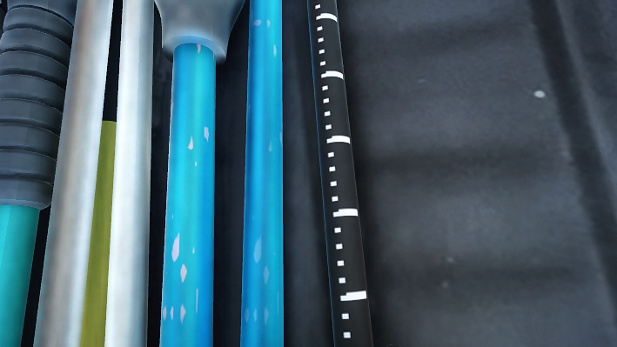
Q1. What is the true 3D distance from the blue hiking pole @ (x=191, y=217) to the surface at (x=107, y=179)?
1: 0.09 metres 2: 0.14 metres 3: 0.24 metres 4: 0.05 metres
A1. 4

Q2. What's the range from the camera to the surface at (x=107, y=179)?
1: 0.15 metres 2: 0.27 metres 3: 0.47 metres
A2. 1

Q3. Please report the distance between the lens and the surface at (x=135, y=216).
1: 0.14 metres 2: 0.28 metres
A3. 1

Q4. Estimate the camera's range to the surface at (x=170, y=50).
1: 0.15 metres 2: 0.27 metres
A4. 1

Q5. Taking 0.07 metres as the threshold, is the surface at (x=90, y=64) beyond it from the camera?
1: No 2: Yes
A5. 2

